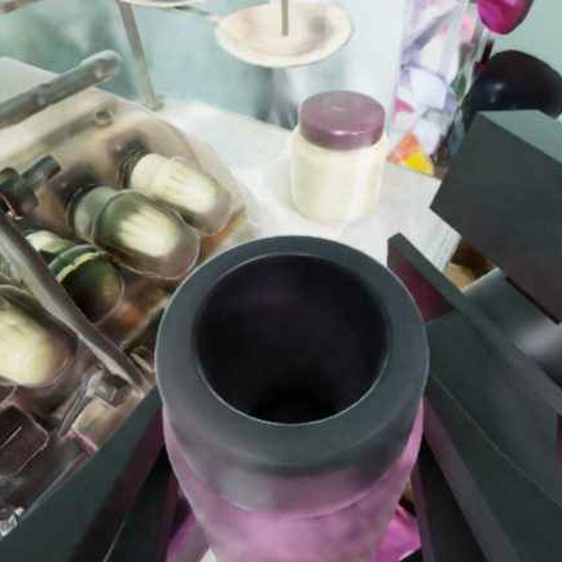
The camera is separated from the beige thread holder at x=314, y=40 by 37.1 centimetres.
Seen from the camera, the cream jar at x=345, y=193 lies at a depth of 39.3 centimetres.
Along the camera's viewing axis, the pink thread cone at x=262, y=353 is 10.1 centimetres out.
